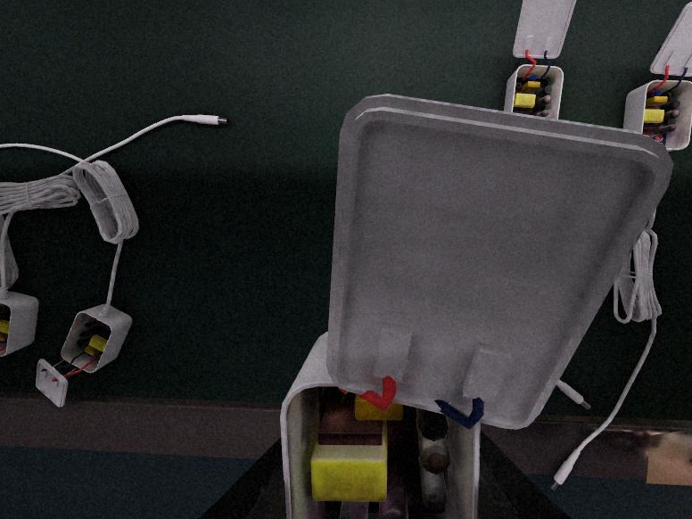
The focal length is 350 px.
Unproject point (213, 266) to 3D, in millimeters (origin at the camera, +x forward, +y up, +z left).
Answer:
(323, -3, 114)

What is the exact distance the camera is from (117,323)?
0.327 meters

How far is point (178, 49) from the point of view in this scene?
29.0cm

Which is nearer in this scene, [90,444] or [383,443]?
[383,443]

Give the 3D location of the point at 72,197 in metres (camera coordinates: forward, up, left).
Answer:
(0.312, 0.055, 0.226)

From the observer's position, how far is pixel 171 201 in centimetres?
31.8

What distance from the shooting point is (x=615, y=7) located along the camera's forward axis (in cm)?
23.0

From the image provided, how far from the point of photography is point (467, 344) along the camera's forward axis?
46 millimetres

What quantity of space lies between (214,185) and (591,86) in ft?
1.048

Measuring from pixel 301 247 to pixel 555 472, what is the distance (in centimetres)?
28.9

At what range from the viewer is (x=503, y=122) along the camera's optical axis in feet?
0.098

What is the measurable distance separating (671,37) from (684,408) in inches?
11.53

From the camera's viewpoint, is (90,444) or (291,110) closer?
(291,110)

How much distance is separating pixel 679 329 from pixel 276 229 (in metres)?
0.347

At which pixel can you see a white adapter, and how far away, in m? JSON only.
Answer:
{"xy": [100, 326], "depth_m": 0.345}

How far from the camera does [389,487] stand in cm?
8.4

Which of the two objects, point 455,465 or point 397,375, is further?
point 455,465

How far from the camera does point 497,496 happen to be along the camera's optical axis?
0.057 meters
